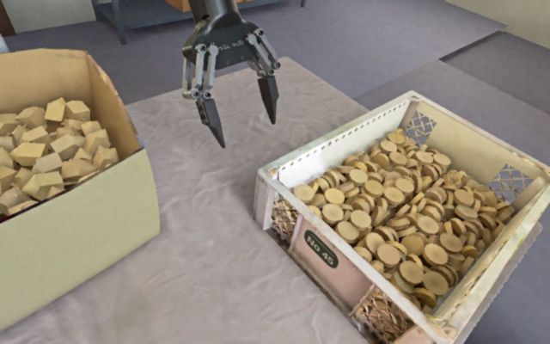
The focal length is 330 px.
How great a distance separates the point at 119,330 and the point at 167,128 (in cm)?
44.1

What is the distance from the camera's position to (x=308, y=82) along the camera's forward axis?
0.97 metres

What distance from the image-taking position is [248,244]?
0.56 meters

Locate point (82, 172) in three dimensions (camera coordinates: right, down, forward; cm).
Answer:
(-30.9, 0.1, 52.5)

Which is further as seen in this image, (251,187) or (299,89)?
(299,89)

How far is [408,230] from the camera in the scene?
562 millimetres

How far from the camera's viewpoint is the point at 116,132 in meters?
0.60

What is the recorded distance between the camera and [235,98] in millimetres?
869

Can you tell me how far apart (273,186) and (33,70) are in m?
0.50

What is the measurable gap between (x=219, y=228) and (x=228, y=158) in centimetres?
18.0

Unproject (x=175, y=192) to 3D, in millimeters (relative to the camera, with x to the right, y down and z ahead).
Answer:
(-190, 39, 625)

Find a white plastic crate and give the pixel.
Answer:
(454, 312)

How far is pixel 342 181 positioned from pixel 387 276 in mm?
202

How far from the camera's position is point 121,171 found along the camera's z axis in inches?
16.20

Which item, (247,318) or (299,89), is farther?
(299,89)

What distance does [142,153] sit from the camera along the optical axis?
16.70 inches

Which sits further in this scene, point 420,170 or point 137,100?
point 137,100

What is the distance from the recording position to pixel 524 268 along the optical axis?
60.48 inches
